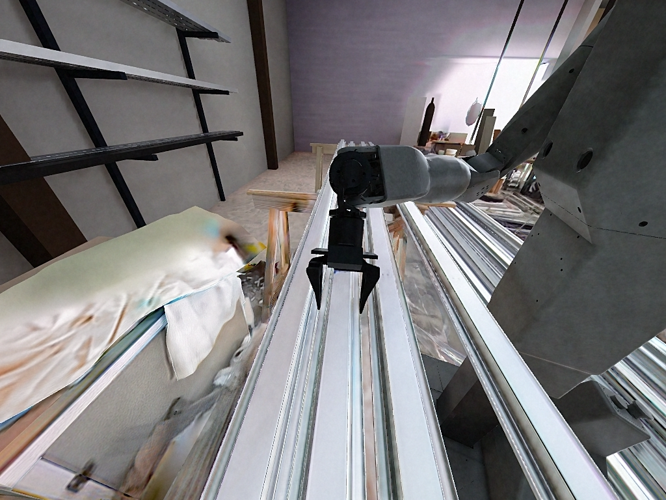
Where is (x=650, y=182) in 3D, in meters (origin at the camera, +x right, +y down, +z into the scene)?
(0.398, -0.084, 0.265)

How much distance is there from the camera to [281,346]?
32.1 centimetres

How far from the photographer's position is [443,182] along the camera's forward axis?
16.51 inches

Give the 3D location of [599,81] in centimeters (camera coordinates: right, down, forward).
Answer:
(38.4, -24.3, 30.5)

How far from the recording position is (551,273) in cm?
39.2

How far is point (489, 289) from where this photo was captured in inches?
61.80

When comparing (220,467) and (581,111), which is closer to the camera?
(220,467)

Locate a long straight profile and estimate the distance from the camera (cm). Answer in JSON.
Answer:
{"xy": [544, 452], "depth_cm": 24.6}

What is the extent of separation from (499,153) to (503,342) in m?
0.463

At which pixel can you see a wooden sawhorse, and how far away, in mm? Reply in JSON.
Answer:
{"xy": [270, 197], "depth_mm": 1064}

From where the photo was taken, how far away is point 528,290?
44.5 centimetres

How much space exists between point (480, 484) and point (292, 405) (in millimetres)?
871

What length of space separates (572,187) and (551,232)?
0.150 m

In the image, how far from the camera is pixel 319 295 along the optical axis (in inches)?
13.44

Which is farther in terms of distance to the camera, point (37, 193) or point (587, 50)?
point (37, 193)

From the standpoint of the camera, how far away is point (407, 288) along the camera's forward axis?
1793mm

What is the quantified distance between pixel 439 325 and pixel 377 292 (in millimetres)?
1281

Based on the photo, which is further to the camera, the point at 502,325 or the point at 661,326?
the point at 502,325

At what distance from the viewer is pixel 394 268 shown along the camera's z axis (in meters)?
0.564
